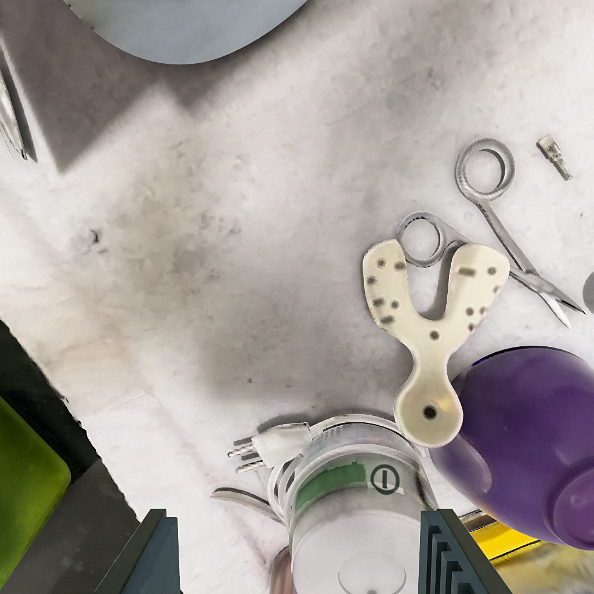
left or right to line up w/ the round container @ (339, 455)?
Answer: Right
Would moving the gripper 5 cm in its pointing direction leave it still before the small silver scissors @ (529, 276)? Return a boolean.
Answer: True
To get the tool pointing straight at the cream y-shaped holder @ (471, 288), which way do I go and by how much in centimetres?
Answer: Right by 8.7 cm, up by 5.6 cm
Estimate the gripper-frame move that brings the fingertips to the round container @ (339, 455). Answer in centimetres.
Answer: Right by 2.2 cm, down by 3.5 cm, forward by 9.7 cm
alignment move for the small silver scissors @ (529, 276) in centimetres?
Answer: Right by 12.6 cm, up by 6.1 cm
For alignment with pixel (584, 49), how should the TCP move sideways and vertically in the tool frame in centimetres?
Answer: Right by 13.7 cm, up by 17.0 cm
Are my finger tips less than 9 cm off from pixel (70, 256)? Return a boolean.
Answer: False
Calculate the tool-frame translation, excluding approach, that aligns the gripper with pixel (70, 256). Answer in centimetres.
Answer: Left by 12.6 cm, up by 7.2 cm
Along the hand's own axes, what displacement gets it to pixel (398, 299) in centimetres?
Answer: Right by 5.0 cm, up by 5.0 cm, forward by 9.2 cm
